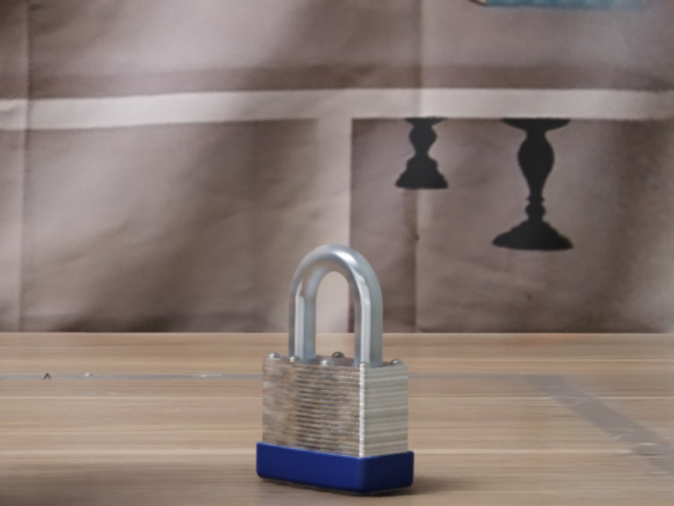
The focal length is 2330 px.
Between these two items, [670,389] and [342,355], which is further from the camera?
[670,389]

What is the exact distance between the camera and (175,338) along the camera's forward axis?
1.287 m

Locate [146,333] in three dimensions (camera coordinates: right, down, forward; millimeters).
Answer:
(-108, 45, 1321)

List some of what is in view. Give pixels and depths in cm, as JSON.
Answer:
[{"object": "padlock", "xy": [354, 427], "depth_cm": 71.9}]

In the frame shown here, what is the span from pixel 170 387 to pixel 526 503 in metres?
0.351

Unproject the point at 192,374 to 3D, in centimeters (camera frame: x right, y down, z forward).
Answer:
(-6.7, 5.7, 109.0)

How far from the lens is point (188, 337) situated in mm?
1294

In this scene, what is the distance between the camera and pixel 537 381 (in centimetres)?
106.7

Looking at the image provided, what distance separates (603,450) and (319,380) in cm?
14.6

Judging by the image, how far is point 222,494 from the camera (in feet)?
2.368

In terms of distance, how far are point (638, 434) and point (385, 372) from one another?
0.607ft

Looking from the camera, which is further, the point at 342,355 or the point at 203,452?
the point at 203,452

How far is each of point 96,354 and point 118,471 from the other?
0.423 m

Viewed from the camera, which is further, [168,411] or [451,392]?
[451,392]

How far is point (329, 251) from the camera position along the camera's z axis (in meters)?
0.735

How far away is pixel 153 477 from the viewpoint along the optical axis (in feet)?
2.483

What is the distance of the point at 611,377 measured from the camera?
1089 mm

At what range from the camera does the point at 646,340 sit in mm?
1295
